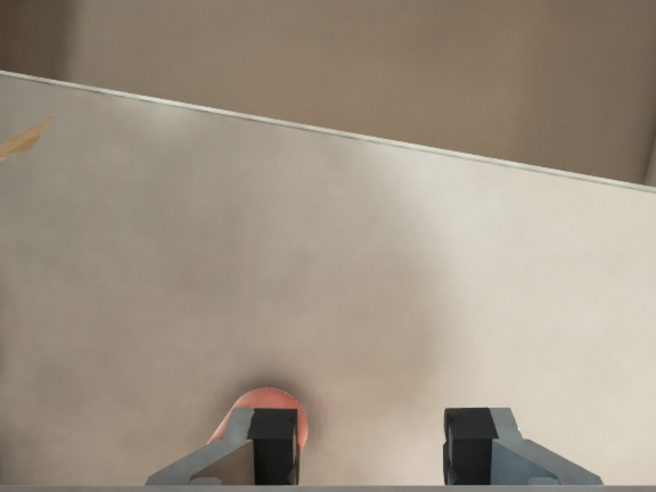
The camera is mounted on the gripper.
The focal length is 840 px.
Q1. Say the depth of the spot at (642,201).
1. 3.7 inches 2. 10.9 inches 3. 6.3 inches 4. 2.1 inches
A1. 2.

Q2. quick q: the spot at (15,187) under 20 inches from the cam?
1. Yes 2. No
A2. 1.

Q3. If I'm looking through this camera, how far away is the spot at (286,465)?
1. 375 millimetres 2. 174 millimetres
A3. 2.

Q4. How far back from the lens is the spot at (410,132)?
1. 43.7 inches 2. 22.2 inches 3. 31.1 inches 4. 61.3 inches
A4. 2.

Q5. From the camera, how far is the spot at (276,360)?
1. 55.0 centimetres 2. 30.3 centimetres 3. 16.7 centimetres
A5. 2.

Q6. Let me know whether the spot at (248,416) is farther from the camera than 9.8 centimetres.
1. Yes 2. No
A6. 1.

